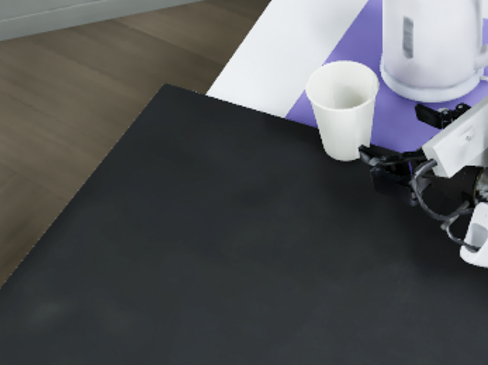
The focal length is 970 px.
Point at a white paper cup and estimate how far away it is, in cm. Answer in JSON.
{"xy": [348, 122], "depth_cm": 118.4}
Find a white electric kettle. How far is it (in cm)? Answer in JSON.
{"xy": [418, 25], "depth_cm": 122.8}
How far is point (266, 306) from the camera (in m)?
1.106
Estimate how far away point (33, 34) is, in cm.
274.1
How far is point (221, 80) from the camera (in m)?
1.408
